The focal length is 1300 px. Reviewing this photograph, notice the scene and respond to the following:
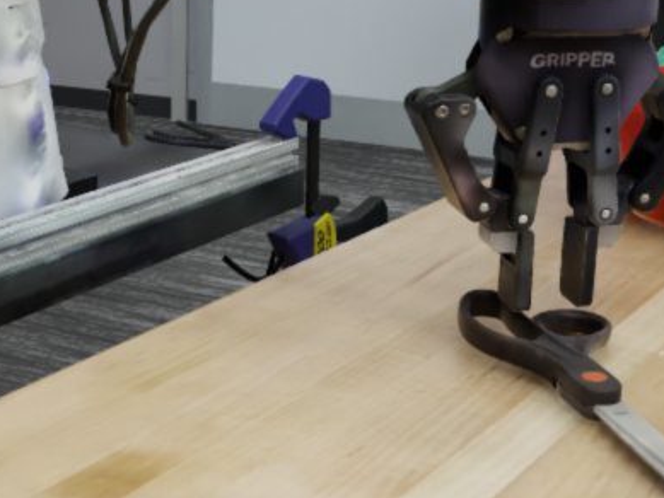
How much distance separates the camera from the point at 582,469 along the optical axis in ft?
1.622

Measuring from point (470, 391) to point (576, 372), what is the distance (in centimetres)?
4.5

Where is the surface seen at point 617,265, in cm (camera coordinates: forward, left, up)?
(72.7, -15.7, -0.9)

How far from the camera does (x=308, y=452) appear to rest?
49.9cm

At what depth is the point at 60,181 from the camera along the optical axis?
2.962 feet

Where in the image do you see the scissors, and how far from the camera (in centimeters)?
[570, 352], 56.3 centimeters

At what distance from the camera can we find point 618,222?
585mm

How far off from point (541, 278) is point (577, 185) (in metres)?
0.117

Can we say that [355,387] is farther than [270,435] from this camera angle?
Yes

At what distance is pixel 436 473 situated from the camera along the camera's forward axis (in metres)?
0.487

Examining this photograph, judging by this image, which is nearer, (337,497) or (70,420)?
(337,497)

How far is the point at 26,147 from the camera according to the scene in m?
0.864

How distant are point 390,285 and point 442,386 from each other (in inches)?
5.03

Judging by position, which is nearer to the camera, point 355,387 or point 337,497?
point 337,497

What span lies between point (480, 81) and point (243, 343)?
0.533 ft

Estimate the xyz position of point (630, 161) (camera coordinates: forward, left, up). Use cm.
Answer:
(59.7, -13.5, 4.0)

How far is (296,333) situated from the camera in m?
0.615

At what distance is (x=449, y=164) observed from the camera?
1.802 ft
